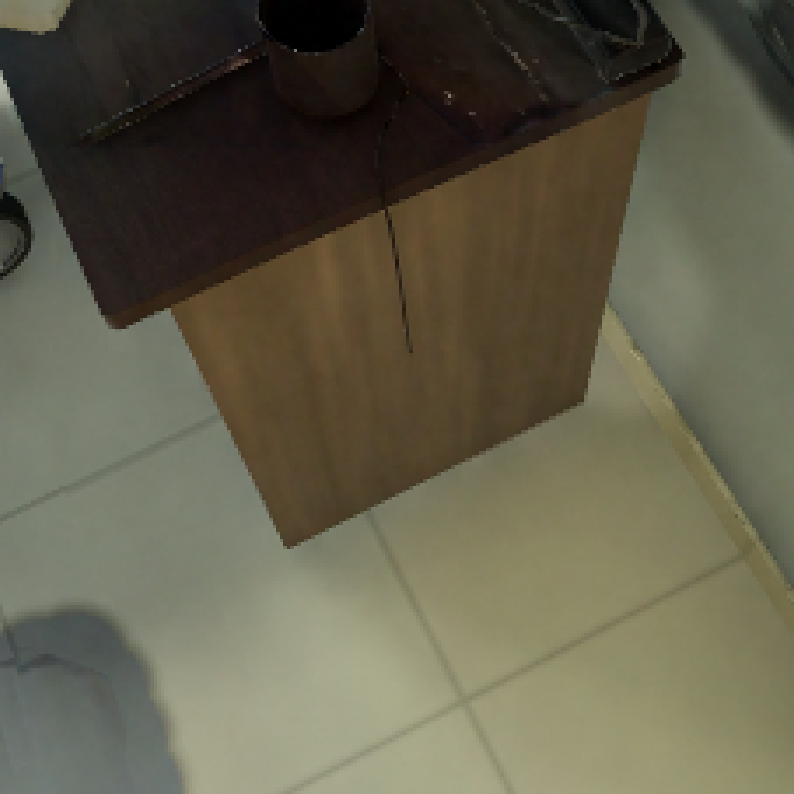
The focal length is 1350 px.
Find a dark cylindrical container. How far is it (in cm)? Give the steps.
Position in the image: (330, 12)
Endpoints: (269, 55), (373, 24)
Apparent span = sqrt((373 - 269)^2 + (55 - 24)^2) = 109 px
Physical span ≈ 7.4 cm
Depth = focal length * physical span / apparent span = 1350 * 7.4 / 109 = 91.7 cm
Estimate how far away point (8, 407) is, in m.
1.735
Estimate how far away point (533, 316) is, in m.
1.345
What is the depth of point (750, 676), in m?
1.525
